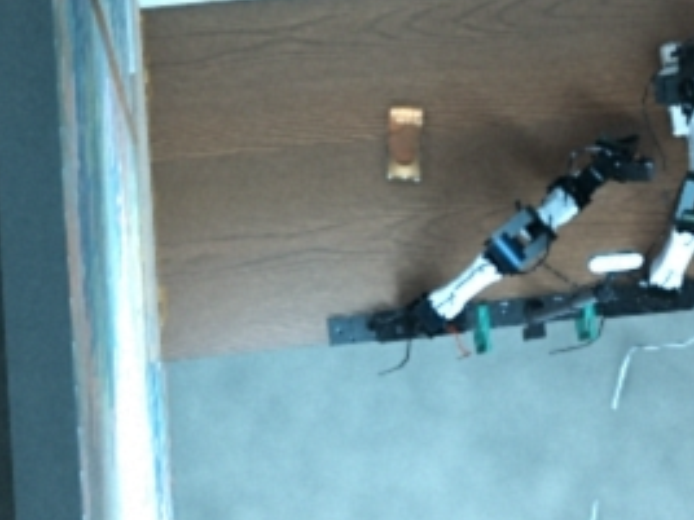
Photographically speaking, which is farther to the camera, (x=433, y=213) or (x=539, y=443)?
(x=539, y=443)

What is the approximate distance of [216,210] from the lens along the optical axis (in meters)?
4.12

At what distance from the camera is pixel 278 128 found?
13.600 ft

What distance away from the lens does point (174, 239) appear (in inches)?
161.63

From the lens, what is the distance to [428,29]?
4.19 m

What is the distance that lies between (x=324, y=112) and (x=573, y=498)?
134.9 cm

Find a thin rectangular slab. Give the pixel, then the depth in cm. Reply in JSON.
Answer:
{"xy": [400, 146], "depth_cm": 414.9}

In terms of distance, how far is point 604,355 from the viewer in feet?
16.12

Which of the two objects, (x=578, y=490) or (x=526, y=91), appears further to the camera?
(x=578, y=490)

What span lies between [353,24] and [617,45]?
1.961 ft

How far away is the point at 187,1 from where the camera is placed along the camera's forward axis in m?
4.15

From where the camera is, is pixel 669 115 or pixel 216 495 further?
pixel 216 495

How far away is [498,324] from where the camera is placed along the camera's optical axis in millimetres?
4117

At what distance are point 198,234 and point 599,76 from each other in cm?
97.1

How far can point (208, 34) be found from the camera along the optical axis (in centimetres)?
415.5

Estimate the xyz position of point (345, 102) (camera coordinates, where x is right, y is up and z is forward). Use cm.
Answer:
(-0.3, 35.4, 416.1)

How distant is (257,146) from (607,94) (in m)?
0.80

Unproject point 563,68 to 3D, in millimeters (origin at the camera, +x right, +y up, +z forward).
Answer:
(486, 431, 4202)
